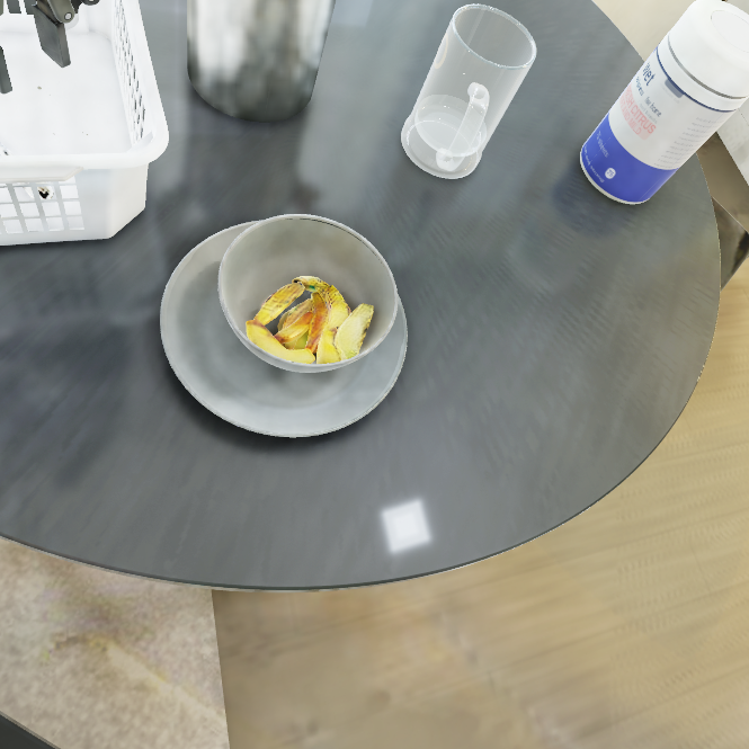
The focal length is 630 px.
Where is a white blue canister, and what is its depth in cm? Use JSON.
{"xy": [630, 136], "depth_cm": 70.0}
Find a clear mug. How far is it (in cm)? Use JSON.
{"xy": [463, 87], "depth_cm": 59.2}
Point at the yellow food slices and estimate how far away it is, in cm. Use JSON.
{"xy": [305, 330], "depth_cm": 50.4}
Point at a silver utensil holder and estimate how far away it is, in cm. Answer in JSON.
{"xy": [272, 54], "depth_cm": 57.0}
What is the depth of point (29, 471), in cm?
42.7
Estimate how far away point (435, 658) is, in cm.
116.1
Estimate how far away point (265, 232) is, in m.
0.507
